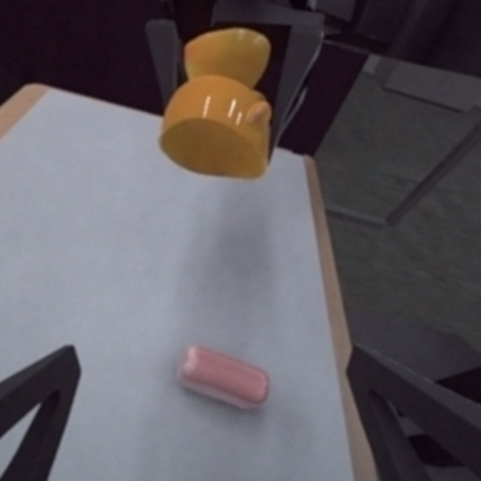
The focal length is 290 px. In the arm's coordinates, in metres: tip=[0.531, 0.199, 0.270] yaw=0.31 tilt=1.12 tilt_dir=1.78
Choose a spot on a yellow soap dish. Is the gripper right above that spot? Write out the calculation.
Yellow soap dish: at (204, 132)
Going straight down, the gripper lands at: (166, 429)
Error right in the image ~ 0.000 m
Error up in the image ~ 0.194 m
Image right, in the arm's axes = (cos(yaw), sin(yaw)) = (cos(0.31), sin(0.31)) = (0.952, 0.305)
Image up, in the arm's axes = (-sin(yaw), cos(yaw)) = (-0.305, 0.952)
Move = error right * image right + error up * image up = 0.000 * (0.952, 0.305) + 0.194 * (-0.305, 0.952) = (-0.059, 0.185) m
New position = tip + move = (0.531, 0.199) + (-0.059, 0.185) = (0.472, 0.384) m
Length of the move = sqrt((-0.059)**2 + 0.185**2) = 0.194 m
Lined up (within 0.02 m)? 0.194 >= 0.02, so no
